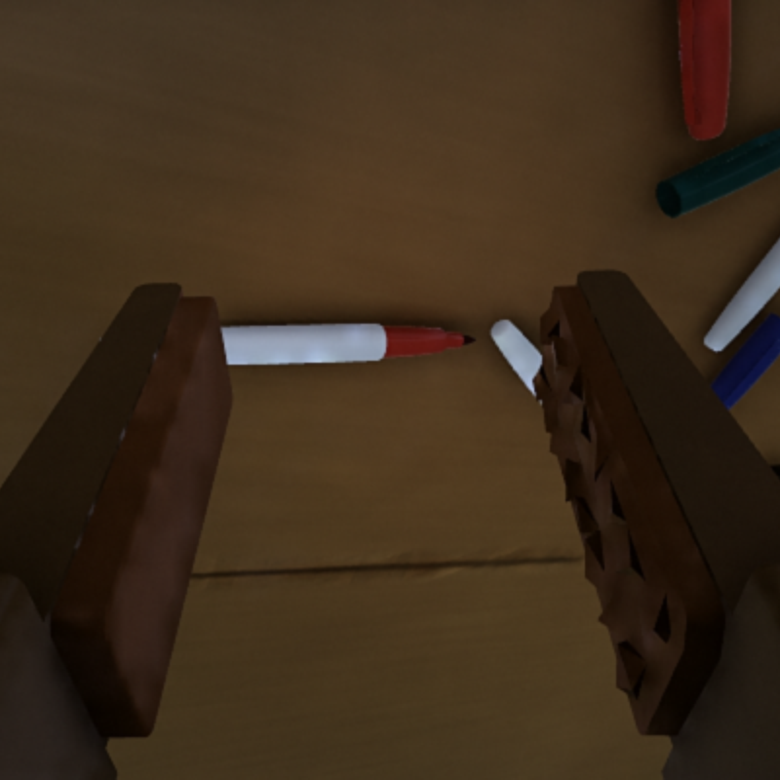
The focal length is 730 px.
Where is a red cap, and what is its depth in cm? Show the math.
Position in the image: (706, 110)
Edge pixels: (680, 70), (729, 70)
Span in the image = 729 - 680 = 49 px
Physical span ≈ 1.5 cm
Distance = focal length · physical span / span in the image = 730 · 1.5 / 49 = 22.3 cm
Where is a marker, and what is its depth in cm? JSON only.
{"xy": [238, 340], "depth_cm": 21.7}
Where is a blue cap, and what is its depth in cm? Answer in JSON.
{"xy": [755, 353], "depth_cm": 30.5}
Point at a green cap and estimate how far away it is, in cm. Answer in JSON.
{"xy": [697, 184], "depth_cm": 23.9}
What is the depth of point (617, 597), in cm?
4.7
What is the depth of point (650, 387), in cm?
5.1
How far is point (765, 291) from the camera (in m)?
0.28
